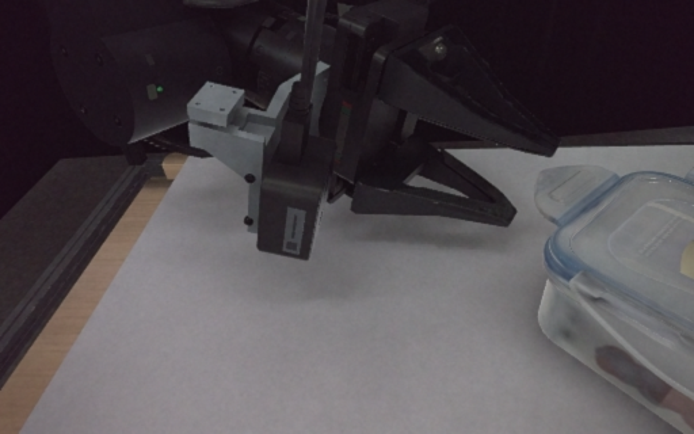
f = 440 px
depth check: pixel (86, 136) vs pixel (323, 95), which is farther
pixel (86, 136)
depth check: pixel (510, 7) vs pixel (437, 166), which is farther
pixel (510, 7)
depth check: pixel (175, 130) vs pixel (485, 91), which is farther
pixel (175, 130)
Is pixel (414, 60) more than 80 millimeters from where the picture was taken? Write 1 for yes and 0 for no.
1
How much is the distance from pixel (175, 130) to pixel (323, 95) (millimeters)? Leave out the unit.
1382
How far from pixel (437, 166) is pixel (414, 60) (millimeters)? Leave out the unit.
74
Quick check: how far is pixel (86, 136) from pixel (510, 7) (millimeters)? Leave out the unit.
1370
